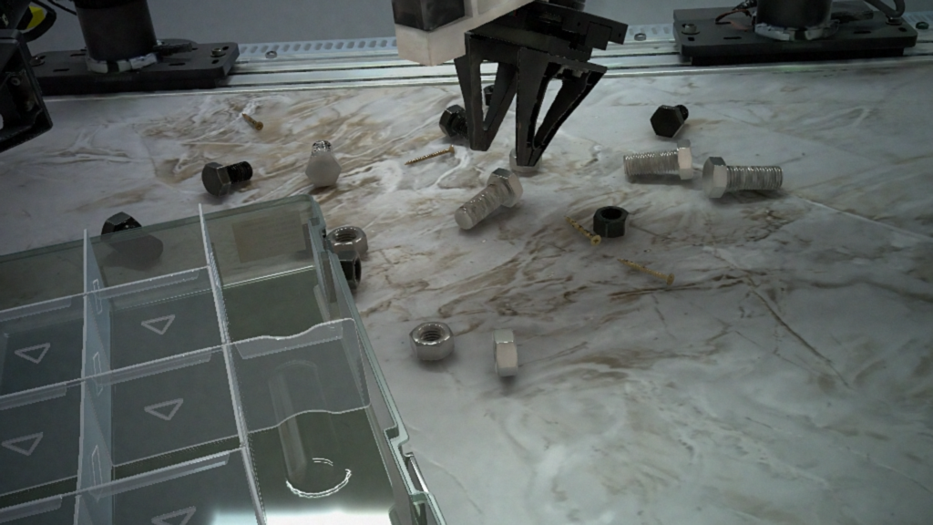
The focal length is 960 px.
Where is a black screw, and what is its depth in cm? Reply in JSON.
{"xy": [672, 119], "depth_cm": 71.1}
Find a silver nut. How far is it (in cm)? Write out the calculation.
Pixel: (444, 338)
Edges: (410, 340), (454, 340)
Size in the image = 454 − 410 = 44 px
Real size ≈ 2.4 cm
Distance = focal length × real size ÷ size in the image = 960 × 2.4 ÷ 44 = 52.4 cm
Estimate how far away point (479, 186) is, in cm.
67.6
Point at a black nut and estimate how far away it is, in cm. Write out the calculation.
Pixel: (619, 220)
Edges: (593, 221), (629, 221)
Size in the image = 629 − 593 = 36 px
Real size ≈ 2.3 cm
Distance = focal length × real size ÷ size in the image = 960 × 2.3 ÷ 36 = 61.3 cm
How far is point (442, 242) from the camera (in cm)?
61.5
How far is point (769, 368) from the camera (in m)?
0.49
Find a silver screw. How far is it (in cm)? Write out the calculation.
Pixel: (483, 205)
Edges: (463, 228), (516, 175)
Size in the image = √((516 − 463)² + (228 − 175)²) = 75 px
Real size ≈ 5.1 cm
Distance = focal length × real size ÷ size in the image = 960 × 5.1 ÷ 75 = 65.3 cm
